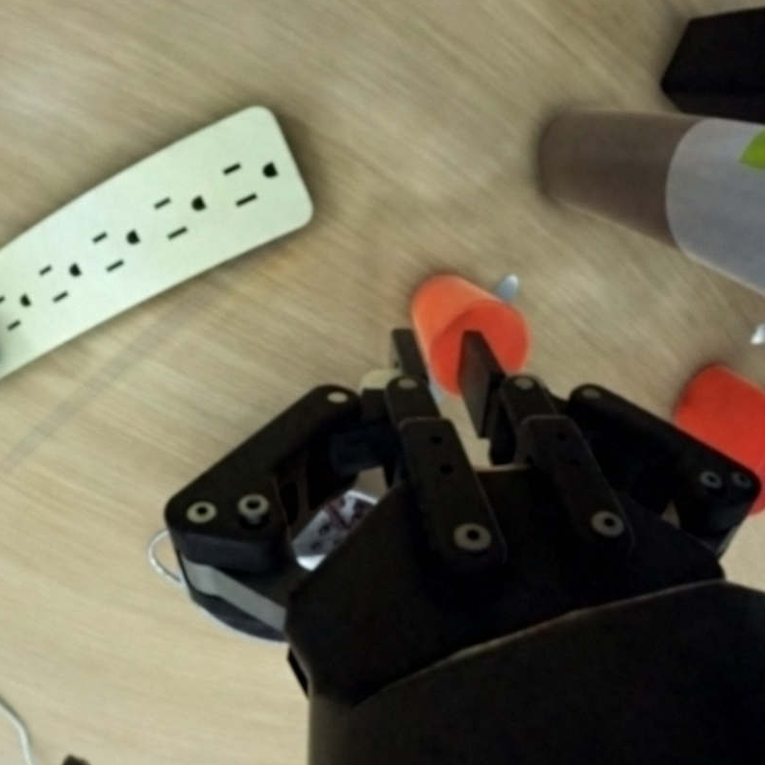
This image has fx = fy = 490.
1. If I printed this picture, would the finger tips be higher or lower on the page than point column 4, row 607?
In the picture, the finger tips appear higher than point column 4, row 607.
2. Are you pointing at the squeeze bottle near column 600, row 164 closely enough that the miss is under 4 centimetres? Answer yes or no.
No
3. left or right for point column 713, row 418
It's right for point column 713, row 418.
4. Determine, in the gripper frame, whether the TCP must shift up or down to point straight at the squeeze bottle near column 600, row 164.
You'd move up.
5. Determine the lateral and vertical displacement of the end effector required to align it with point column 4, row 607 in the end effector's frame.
Correction is 31.3 centimetres left and 24.6 centimetres down.
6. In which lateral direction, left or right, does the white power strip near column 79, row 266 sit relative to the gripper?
Left for the white power strip near column 79, row 266.
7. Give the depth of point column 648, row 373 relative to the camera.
25.9 centimetres.
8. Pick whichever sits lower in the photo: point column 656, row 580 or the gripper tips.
In the photo, point column 656, row 580 appears lower than the gripper tips.
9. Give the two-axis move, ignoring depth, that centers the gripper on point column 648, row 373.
Jog 15.6 centimetres right and 5.0 centimetres down.
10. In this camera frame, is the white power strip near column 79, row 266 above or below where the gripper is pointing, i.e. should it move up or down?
Up, in the camera frame.
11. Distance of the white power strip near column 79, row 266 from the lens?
Somewhere near 17.4 centimetres.
